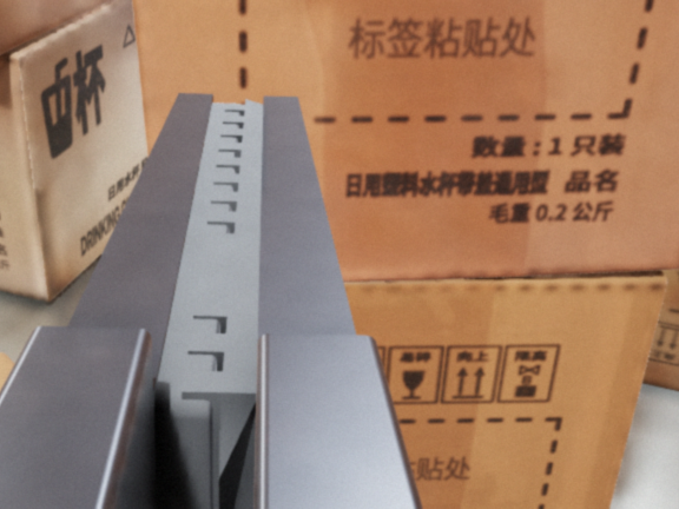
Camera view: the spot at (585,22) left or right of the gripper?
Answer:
Right
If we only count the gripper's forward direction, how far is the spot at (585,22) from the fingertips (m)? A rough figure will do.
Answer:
Approx. 0.10 m
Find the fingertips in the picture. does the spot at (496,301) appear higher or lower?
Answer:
Lower
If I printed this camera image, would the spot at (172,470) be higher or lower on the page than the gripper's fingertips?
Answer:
Lower
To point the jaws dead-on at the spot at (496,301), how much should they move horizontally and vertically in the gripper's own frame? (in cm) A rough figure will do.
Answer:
6 cm to the right, 8 cm down
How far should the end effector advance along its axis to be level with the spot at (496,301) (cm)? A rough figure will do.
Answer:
Approx. 11 cm
